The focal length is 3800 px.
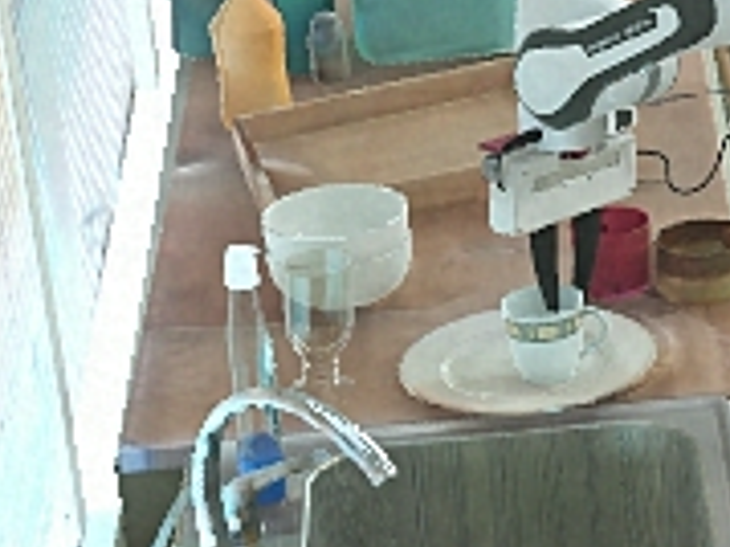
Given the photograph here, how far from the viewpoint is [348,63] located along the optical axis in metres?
4.882

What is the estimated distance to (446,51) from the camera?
4.825m

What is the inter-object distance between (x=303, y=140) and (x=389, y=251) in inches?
20.94

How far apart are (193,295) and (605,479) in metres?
0.615

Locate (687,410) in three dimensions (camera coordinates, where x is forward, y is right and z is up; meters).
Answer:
(3.815, 0.324, -0.137)

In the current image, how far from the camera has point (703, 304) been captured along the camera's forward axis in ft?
13.248

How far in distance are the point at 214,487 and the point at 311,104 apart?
127.6 centimetres

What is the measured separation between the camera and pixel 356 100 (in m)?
4.643

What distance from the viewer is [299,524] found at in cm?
367.0

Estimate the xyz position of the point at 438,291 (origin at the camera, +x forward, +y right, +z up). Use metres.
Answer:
(4.161, 0.080, -0.020)

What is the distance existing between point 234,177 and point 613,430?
887 mm

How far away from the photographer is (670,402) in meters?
3.830

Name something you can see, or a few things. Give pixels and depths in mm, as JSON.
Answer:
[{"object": "clear drinking glass", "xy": [303, 275], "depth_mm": 3924}, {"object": "white cup", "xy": [532, 328], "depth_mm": 3849}, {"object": "white bowl", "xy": [381, 226], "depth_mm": 4088}, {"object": "brown cup", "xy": [723, 259], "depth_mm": 4018}]

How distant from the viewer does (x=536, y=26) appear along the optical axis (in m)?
3.794

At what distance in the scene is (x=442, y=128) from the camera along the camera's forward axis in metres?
4.602
